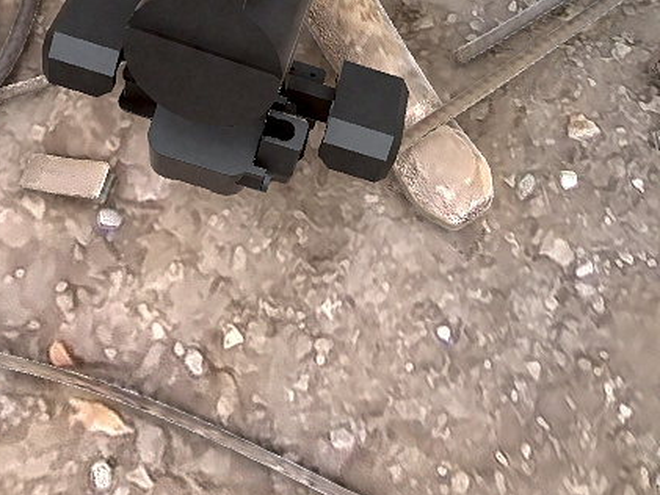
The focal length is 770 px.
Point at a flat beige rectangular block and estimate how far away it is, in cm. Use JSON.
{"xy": [79, 179], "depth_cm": 49.5}
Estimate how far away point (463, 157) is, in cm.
46.9
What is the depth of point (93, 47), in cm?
38.1
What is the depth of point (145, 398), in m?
0.469
